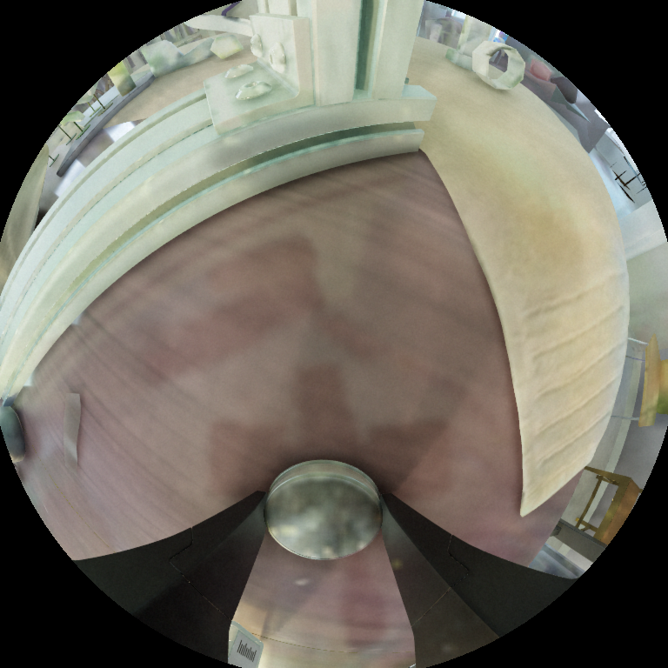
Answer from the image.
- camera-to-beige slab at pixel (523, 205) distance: 97 millimetres
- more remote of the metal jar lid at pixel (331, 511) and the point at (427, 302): The point at (427, 302)
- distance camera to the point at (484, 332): 89 millimetres
